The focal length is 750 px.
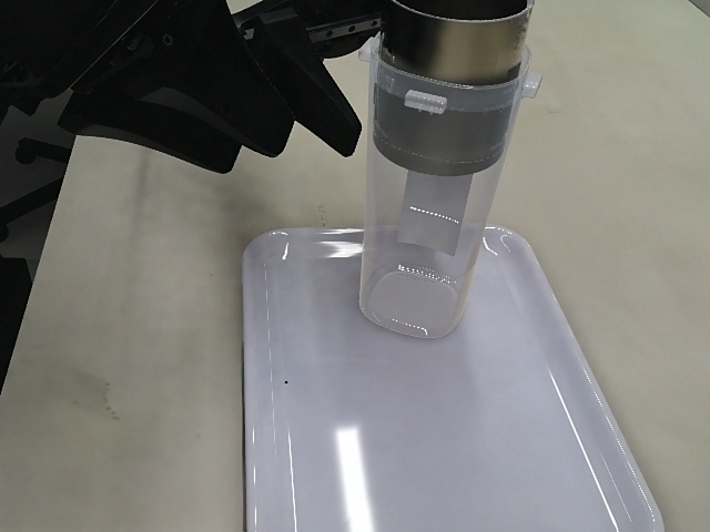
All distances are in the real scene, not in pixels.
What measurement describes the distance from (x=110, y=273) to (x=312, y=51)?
20.9cm

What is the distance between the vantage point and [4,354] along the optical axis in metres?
0.805

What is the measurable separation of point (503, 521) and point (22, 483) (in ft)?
0.762

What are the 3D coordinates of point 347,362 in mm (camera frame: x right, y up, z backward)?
(-4, -56, -433)

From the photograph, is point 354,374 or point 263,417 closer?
point 263,417

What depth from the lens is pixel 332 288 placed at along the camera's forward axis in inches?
18.95

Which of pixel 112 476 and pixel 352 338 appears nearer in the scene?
pixel 112 476

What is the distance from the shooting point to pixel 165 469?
1.228 feet

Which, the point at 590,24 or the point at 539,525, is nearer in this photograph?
the point at 539,525

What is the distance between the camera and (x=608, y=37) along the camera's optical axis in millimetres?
834

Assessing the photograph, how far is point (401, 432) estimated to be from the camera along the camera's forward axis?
39.7 cm

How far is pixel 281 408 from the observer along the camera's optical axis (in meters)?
0.404

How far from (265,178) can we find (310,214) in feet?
0.184

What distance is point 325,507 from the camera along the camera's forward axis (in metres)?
0.361

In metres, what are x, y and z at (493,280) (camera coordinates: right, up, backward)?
(0.091, -0.010, -0.497)

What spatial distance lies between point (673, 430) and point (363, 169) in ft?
0.985

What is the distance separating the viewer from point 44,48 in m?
0.262
